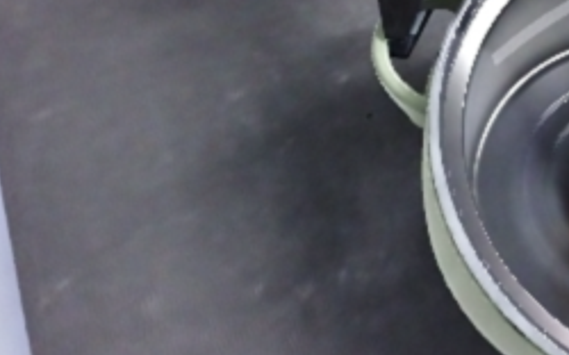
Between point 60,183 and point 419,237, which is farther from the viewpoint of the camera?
point 60,183

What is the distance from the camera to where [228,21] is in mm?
481

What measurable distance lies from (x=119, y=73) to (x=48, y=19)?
0.271 feet

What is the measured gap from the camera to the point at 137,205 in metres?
0.45

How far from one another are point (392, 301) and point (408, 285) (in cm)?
1.6

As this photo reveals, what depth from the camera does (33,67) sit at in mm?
508

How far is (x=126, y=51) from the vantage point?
49.3cm

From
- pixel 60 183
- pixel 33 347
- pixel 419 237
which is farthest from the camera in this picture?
pixel 60 183

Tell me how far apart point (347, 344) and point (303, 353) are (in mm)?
31

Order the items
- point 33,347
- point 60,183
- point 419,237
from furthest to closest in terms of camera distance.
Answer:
point 60,183, point 33,347, point 419,237

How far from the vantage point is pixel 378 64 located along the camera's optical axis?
10.52 inches

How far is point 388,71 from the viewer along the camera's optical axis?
265mm

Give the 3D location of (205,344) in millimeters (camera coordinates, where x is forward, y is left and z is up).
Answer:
(403, 52, -118)

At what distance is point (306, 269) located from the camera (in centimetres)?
40.2

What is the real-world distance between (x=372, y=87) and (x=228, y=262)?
171 mm

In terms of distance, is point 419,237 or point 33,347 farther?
point 33,347

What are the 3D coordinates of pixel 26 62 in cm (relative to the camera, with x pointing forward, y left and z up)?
(51.1, 20.0, 9.0)

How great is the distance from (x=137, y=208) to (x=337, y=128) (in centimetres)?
16.1

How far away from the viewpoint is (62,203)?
464 millimetres

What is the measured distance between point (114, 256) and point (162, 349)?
79mm

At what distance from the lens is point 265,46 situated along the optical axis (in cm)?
46.6

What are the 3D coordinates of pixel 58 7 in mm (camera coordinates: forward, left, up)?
(521, 178, 137)
